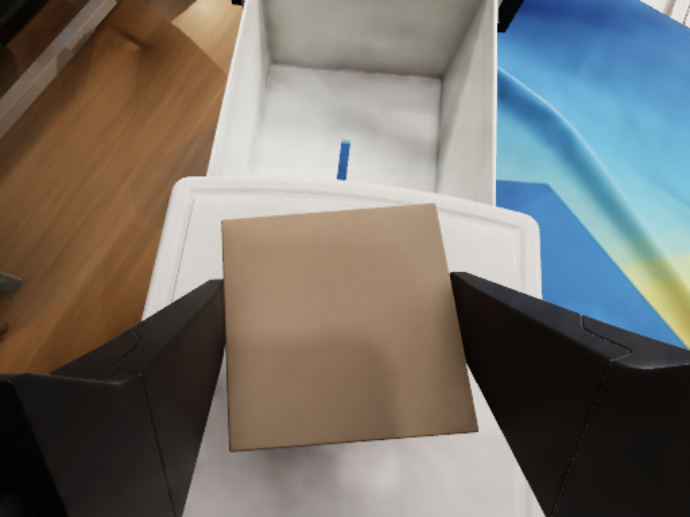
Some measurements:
Of the brown cube at (342, 360) and the spot at pixel (171, 228), the one nearer the lens is the brown cube at (342, 360).
The spot at pixel (558, 78) lies at roughly 48 centimetres from the camera.
The camera is separated from the spot at pixel (376, 156) by 31 centimetres.
The difference in camera distance, the spot at pixel (477, 65) minus the spot at pixel (214, 373), is 17 centimetres.
The estimated distance from the spot at pixel (558, 78) to the brown cube at (342, 360) is 49 centimetres.
